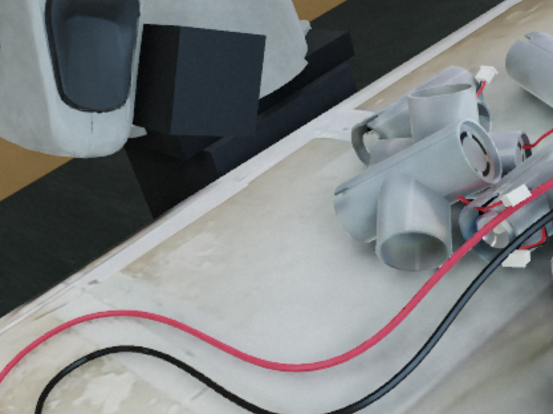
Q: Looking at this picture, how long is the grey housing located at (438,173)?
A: About 75 mm.
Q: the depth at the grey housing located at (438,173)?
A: Approximately 382 mm.
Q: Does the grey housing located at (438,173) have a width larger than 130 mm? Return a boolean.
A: False
